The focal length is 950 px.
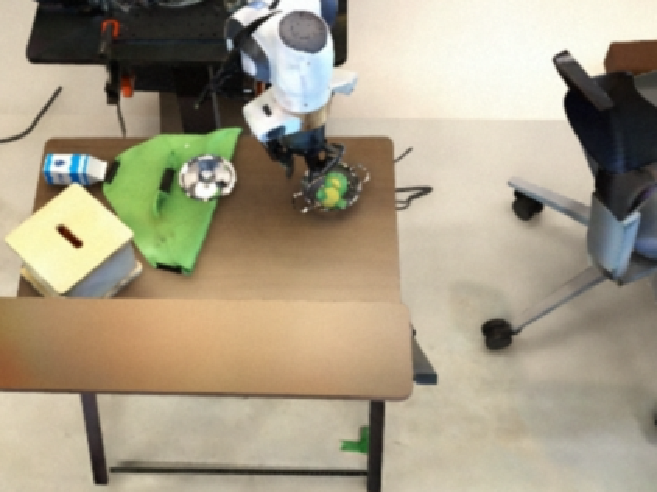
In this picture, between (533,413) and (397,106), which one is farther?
(397,106)

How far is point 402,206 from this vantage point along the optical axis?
2.494m

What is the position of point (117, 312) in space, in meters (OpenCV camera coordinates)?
(-0.310, 0.097, 1.376)

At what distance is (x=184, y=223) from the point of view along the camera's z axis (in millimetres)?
1602

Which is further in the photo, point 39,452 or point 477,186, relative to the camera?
point 477,186

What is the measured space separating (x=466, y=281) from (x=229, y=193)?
0.912 meters

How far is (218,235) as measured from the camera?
5.236ft

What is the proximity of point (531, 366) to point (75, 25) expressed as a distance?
1.274 m

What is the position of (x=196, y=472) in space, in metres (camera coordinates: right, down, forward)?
(-0.287, 0.496, 2.059)

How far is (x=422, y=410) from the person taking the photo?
219.5 centimetres

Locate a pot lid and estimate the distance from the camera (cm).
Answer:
(210, 170), 165.3 cm

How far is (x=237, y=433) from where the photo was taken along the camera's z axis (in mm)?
2153

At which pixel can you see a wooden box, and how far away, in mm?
(61, 276), 1423 mm

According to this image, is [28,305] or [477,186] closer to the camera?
[28,305]

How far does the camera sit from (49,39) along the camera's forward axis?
1.758 m

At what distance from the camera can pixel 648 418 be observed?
2.198 meters

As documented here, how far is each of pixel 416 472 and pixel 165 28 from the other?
1.092 m

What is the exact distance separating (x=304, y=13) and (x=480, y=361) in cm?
117.2

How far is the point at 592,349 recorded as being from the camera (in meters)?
2.286

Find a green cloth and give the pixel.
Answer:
(151, 209)
